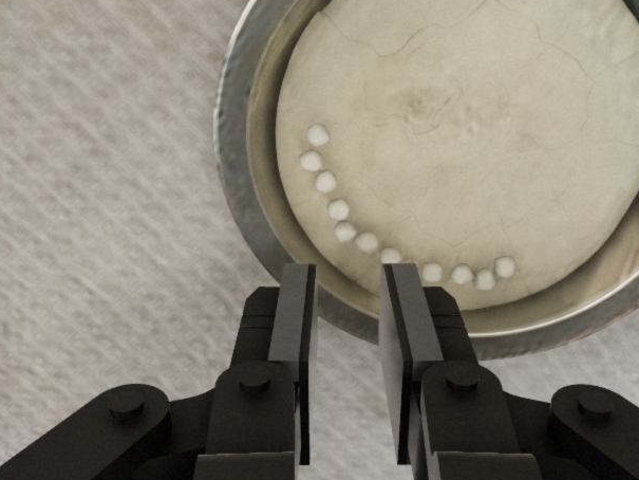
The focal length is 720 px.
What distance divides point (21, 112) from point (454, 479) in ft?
0.607

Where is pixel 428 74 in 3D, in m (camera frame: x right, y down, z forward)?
(0.029, -0.044, 0.192)

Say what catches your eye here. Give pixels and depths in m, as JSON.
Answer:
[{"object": "cream food", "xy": [482, 135], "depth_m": 0.199}]

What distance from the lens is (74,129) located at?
0.223m

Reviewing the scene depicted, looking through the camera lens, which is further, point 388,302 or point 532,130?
point 532,130

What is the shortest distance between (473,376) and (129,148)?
15.2 cm

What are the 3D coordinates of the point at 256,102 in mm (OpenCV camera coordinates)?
(-16, -35, 183)

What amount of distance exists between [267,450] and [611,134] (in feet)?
0.481

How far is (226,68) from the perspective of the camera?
17.8 cm

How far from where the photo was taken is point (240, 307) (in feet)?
0.828

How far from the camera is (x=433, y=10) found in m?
0.185

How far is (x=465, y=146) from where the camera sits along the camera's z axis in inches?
7.87

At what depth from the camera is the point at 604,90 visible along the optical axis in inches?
7.67

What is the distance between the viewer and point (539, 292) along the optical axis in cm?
22.0

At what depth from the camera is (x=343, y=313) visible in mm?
210

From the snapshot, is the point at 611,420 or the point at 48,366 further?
the point at 48,366

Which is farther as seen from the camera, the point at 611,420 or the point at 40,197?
the point at 40,197

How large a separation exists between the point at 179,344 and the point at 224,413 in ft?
0.526
